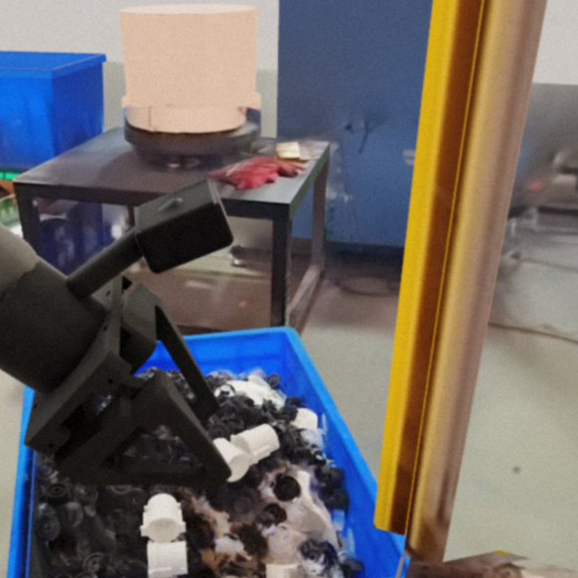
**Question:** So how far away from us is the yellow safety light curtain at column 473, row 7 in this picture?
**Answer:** 44.2 centimeters

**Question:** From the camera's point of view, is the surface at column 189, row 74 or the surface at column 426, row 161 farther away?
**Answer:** The surface at column 189, row 74

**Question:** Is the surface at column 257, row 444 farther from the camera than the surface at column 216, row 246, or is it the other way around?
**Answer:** The surface at column 257, row 444

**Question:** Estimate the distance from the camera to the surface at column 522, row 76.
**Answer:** 44.9 centimeters

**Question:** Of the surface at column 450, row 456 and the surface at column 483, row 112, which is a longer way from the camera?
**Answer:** The surface at column 450, row 456

